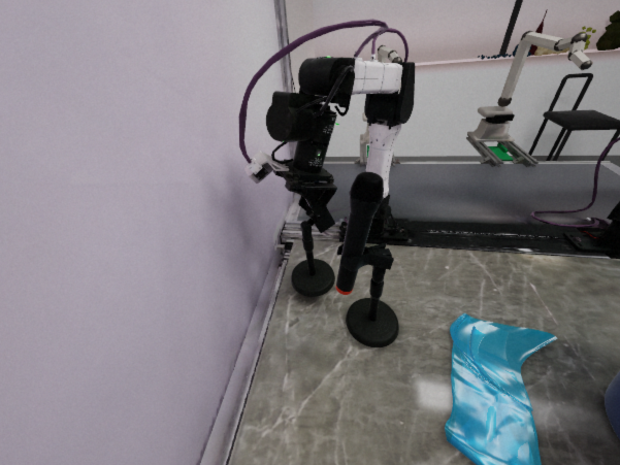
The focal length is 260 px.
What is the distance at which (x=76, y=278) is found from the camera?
0.23 m

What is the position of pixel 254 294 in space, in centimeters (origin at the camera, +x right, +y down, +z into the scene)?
(-15.5, 16.2, 71.0)

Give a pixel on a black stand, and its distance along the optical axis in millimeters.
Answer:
(305, 276), 670 millimeters

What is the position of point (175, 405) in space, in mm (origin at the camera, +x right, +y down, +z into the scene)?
(-207, 260, 407)

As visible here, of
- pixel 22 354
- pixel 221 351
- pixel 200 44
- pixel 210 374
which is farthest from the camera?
pixel 221 351

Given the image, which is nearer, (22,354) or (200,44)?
(22,354)

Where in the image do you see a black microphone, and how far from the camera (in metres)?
[360, 211], 0.387 metres

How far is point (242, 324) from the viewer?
0.65 metres

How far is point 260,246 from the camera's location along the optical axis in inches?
28.64

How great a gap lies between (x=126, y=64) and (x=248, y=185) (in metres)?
0.36

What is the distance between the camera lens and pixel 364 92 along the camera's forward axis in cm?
47.4

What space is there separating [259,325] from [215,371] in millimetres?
153

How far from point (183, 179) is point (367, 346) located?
48.6cm

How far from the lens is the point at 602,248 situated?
729 millimetres

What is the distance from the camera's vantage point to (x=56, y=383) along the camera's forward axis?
0.23m

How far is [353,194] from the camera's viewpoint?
37.9 cm

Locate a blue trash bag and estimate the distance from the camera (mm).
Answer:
(497, 449), 445 mm

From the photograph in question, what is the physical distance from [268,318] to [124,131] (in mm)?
509

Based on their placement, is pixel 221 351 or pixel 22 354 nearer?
pixel 22 354

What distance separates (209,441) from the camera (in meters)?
0.49
